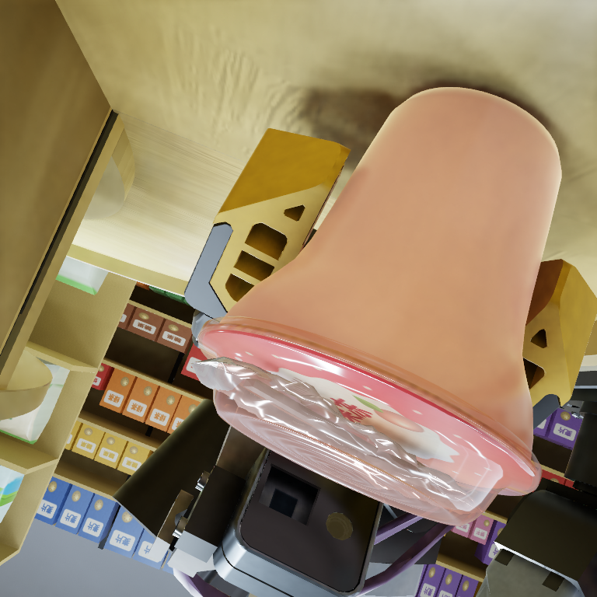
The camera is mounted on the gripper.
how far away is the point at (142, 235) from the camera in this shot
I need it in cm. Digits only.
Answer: 66.9
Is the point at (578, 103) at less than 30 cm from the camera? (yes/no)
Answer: yes
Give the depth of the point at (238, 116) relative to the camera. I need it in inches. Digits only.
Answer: 10.6
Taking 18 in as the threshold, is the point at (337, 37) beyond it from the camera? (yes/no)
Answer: no
